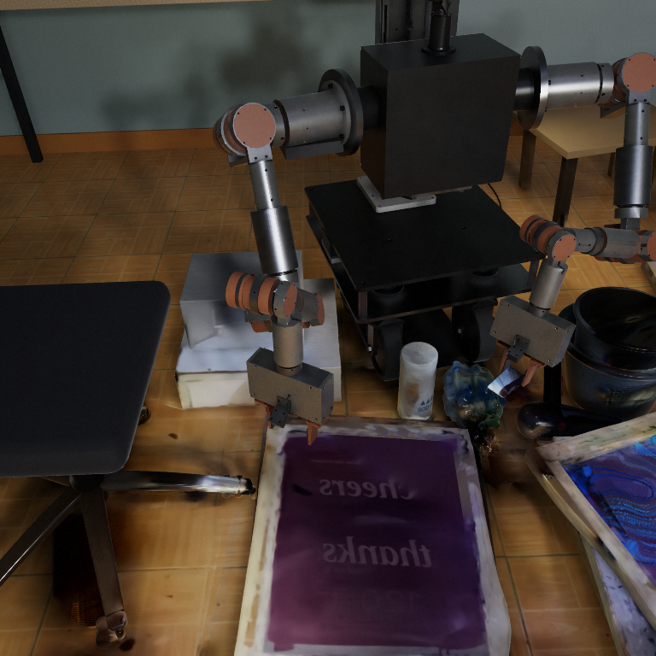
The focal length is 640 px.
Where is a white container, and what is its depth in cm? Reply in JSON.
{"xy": [419, 407], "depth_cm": 158.4}
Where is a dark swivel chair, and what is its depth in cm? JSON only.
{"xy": [103, 365], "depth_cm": 108.7}
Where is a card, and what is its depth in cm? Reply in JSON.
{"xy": [507, 386], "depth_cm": 130.5}
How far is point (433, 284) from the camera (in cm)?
158.3
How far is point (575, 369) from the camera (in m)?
1.587
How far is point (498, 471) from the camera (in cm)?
150.2
